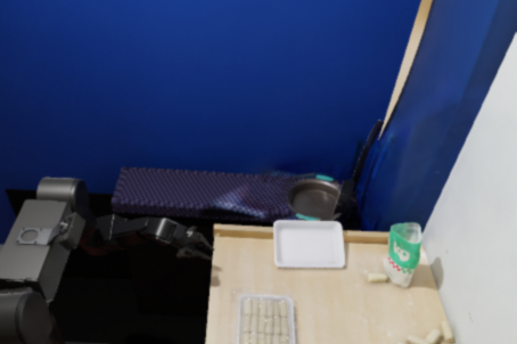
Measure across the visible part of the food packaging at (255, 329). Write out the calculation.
Actual size ≈ 20.3 cm
Edge pixels: (231, 328), (299, 331)
Apparent size = √((299 - 231)² + (331 - 328)²) = 68 px
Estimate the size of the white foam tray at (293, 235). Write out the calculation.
Actual size ≈ 24.0 cm
Edge pixels: (274, 243), (343, 243)
Apparent size = 343 - 274 = 69 px
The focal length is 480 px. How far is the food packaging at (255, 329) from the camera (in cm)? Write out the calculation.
Depth = focal length · actual size / apparent size = 480 · 20.3 / 68 = 143.3 cm
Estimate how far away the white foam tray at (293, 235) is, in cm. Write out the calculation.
Depth = focal length · actual size / apparent size = 480 · 24.0 / 69 = 167.0 cm
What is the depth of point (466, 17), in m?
1.325
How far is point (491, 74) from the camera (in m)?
1.302
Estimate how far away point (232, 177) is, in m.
2.039
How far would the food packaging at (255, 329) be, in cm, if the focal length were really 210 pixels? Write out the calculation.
Depth = focal length · actual size / apparent size = 210 · 20.3 / 68 = 62.7 cm
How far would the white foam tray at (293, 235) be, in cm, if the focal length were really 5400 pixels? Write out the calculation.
Depth = focal length · actual size / apparent size = 5400 · 24.0 / 69 = 1878.3 cm
